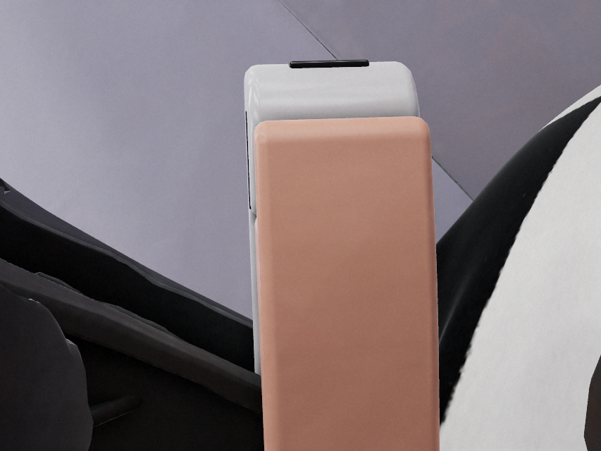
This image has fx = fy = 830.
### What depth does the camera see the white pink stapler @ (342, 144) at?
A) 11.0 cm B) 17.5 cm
A)

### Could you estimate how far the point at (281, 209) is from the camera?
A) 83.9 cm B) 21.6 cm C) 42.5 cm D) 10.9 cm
D)

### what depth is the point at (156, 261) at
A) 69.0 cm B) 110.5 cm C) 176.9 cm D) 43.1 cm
A)

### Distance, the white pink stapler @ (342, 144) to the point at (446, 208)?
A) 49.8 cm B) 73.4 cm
B)

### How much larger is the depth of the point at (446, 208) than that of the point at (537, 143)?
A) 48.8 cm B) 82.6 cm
A)

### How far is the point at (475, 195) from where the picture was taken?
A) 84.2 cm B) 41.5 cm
A)

